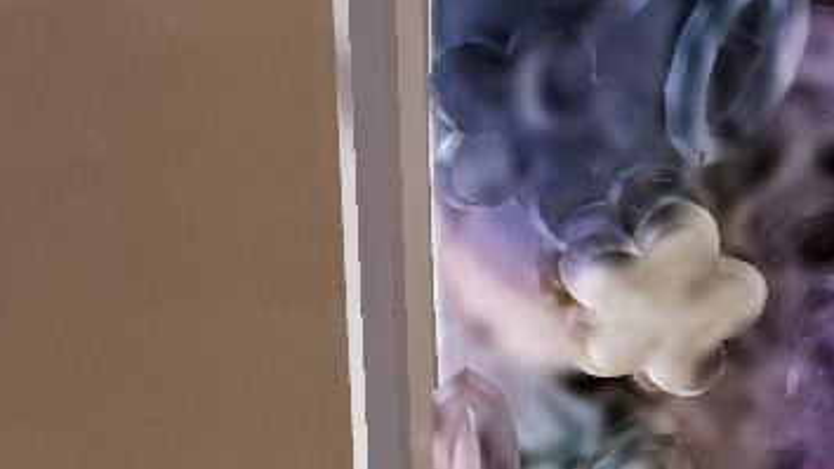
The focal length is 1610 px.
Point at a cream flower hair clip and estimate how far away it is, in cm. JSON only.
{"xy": [639, 305], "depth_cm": 14.5}
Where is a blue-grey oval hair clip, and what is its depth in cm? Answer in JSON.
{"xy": [788, 20], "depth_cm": 14.6}
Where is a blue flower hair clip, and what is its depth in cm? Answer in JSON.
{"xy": [545, 142], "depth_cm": 15.0}
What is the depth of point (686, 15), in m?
0.152
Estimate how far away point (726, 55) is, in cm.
15.2
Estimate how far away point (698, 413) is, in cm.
15.6
